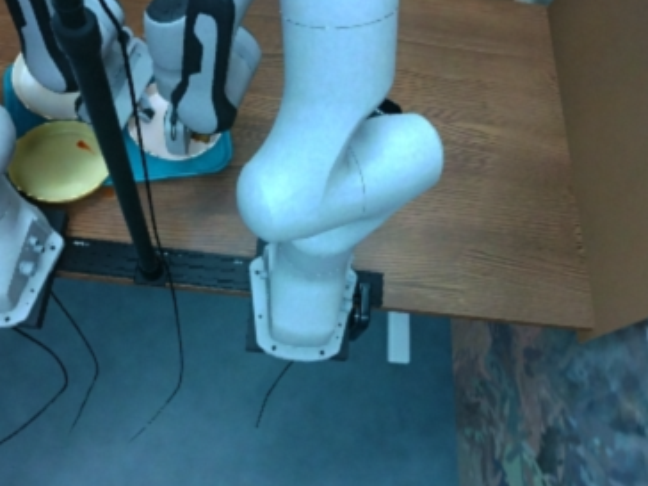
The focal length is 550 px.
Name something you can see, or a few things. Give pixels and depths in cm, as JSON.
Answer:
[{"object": "teal tray", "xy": [164, 168], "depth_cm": 103.0}]

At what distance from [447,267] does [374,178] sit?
489mm

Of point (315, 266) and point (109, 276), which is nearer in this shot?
point (315, 266)

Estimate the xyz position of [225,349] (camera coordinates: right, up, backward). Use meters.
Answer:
(-0.303, -0.325, -1.639)

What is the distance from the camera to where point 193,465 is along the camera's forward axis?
149.4 cm

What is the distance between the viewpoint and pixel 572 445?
111.4 cm

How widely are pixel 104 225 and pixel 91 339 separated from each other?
751mm

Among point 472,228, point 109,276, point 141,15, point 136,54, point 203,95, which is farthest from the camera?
point 141,15

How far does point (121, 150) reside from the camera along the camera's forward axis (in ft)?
1.88

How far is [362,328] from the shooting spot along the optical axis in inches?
37.77

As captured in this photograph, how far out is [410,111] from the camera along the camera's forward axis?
46.73 inches

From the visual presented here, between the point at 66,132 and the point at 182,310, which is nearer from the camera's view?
the point at 66,132

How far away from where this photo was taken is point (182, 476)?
4.851ft

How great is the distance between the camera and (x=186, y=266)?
0.95 meters

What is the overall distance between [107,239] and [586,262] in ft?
2.99

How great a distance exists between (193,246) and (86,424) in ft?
2.73

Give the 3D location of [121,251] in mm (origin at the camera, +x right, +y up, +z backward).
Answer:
(-354, -16, -937)

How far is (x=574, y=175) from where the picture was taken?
118.5cm
